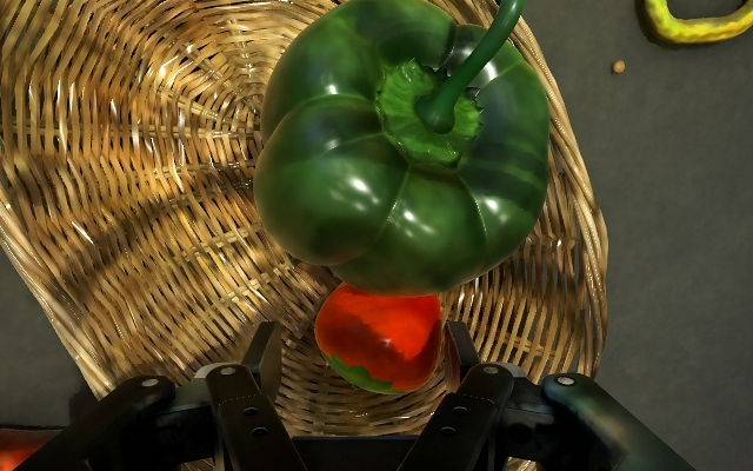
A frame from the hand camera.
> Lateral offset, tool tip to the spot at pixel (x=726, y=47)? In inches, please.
Right by 6.0 in.
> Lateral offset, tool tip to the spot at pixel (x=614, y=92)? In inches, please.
Right by 4.0 in.
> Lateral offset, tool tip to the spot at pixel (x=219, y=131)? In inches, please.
Left by 2.0 in.
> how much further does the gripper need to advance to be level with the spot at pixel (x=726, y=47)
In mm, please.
73 mm.
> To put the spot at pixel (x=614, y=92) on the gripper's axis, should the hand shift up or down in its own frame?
Up.
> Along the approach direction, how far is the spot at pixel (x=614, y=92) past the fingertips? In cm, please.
6.1 cm.
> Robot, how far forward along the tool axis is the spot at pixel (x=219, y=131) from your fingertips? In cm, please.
1.9 cm.
